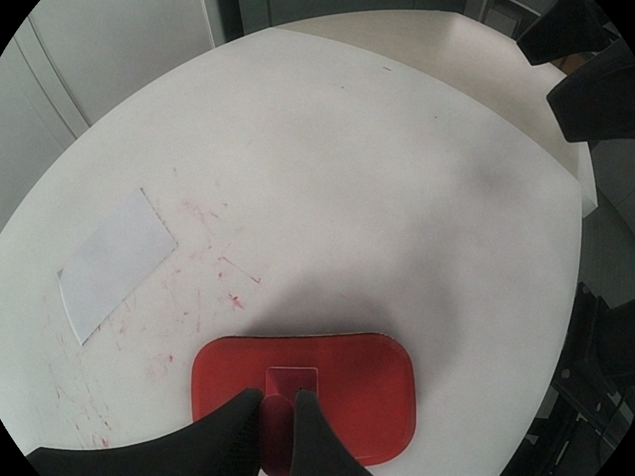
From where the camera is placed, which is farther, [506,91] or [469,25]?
[469,25]

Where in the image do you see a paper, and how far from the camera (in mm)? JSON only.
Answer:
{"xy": [135, 248], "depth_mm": 196}

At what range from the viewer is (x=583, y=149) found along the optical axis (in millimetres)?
338

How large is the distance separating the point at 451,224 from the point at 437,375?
0.431 ft

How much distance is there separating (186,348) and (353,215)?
172mm

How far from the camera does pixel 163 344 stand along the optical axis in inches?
6.28

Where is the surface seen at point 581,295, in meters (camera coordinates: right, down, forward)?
(0.293, 0.064, 0.162)

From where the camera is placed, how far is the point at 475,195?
0.734 ft

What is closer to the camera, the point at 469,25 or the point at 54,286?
the point at 54,286

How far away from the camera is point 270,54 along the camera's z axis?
37.5 cm

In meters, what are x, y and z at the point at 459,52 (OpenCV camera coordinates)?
(0.359, -0.471, 0.444)

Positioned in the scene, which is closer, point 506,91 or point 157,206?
point 157,206

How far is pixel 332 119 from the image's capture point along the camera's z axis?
272mm

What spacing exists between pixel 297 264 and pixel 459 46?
74.1 centimetres

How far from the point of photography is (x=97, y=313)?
0.165 meters

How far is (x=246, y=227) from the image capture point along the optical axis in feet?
0.677

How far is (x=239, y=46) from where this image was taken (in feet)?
1.350

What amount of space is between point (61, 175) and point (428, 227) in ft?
1.762
